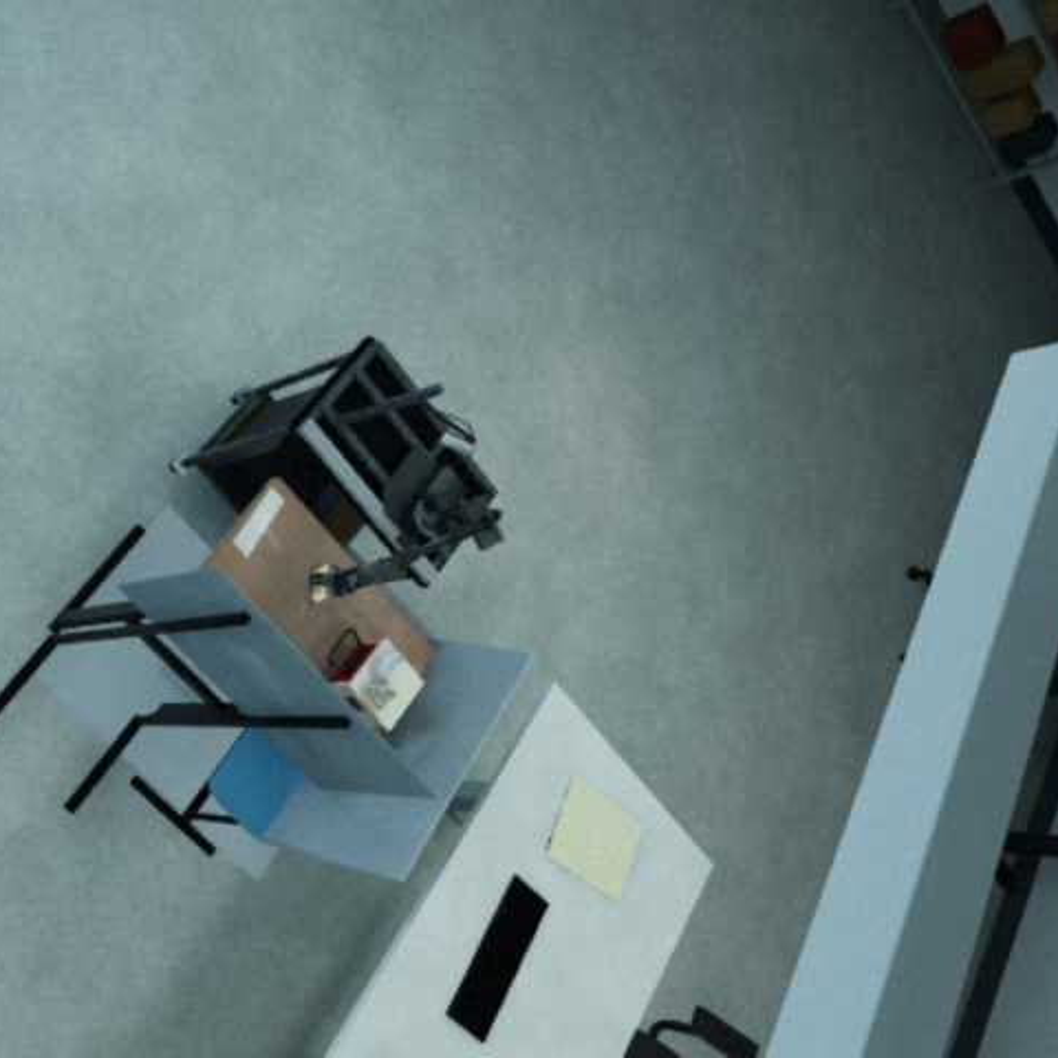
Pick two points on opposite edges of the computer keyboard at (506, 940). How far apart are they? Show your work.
Real span ≈ 35.6 cm
Edges: (464, 1028), (532, 888)
Apparent span = √((532 - 464)² + (1028 - 888)²) = 156 px
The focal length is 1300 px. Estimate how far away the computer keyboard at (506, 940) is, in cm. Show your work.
Distance from the camera = focal length · real span / apparent span = 1300 · 35.6 / 156 = 296.7 cm
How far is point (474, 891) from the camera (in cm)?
301.1
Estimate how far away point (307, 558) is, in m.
2.911
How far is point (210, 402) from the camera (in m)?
3.576
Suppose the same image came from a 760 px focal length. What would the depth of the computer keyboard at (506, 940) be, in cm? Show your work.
Distance from the camera = focal length · real span / apparent span = 760 · 35.6 / 156 = 173.4 cm
